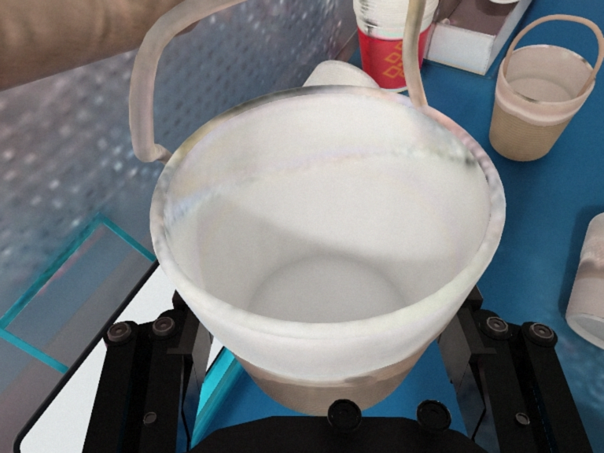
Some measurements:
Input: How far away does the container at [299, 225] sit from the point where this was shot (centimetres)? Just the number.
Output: 14.0
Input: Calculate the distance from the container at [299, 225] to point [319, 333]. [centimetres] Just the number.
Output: 7.4
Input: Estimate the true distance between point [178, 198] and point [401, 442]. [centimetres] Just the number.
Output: 6.5
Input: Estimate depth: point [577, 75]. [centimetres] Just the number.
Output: 34.3
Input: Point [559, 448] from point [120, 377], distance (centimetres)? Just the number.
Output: 8.6
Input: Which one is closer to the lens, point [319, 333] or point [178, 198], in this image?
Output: point [319, 333]
